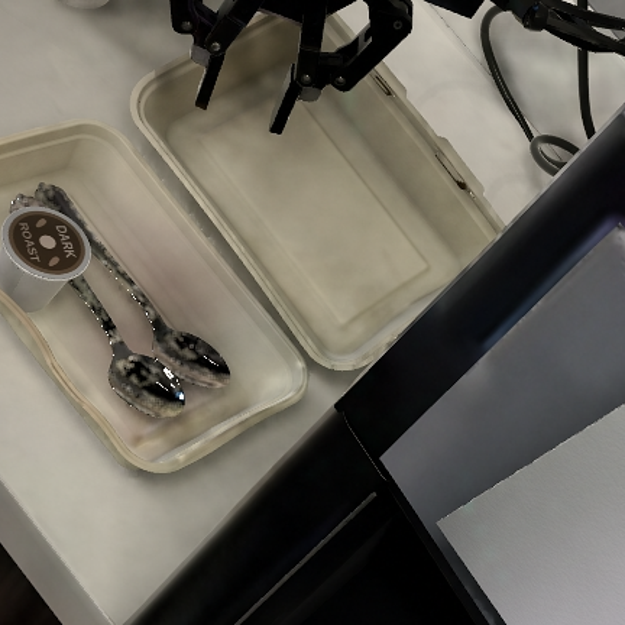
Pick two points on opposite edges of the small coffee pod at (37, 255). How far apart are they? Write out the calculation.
Physical size ~ 4.6 cm
Opposite edges: (4, 222), (64, 283)
Apparent size = sqrt((64 - 4)**2 + (283 - 222)**2) = 86 px
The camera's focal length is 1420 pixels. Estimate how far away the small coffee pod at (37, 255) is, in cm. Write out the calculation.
Distance from the camera = focal length * physical size / apparent size = 1420 * 4.6 / 86 = 76.0 cm
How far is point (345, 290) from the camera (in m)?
0.942
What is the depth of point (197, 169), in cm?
94.4
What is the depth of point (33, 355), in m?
0.794
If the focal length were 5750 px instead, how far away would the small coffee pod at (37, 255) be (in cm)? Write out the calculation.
Distance from the camera = focal length * physical size / apparent size = 5750 * 4.6 / 86 = 307.6 cm
